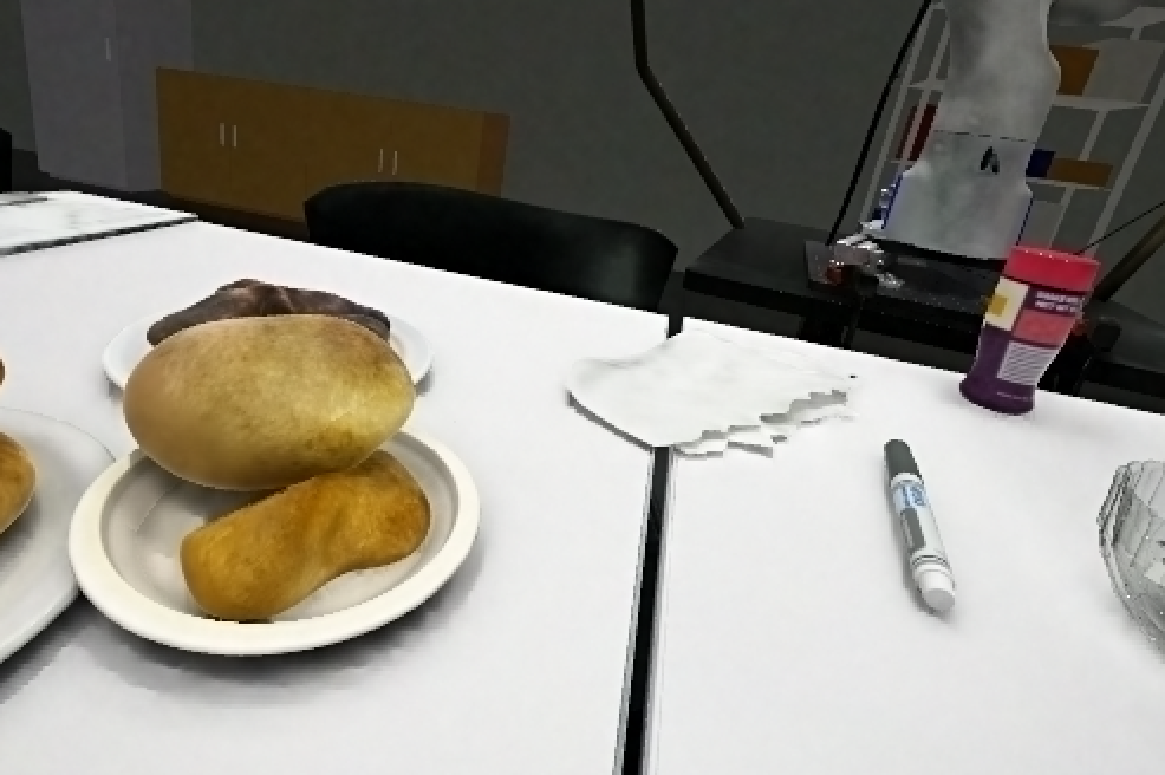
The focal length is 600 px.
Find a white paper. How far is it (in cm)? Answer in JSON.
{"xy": [747, 391], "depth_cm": 41.3}
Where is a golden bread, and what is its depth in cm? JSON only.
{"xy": [287, 369], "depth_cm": 21.9}
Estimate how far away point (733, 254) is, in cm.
91.3
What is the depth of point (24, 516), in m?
0.22
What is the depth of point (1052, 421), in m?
0.46
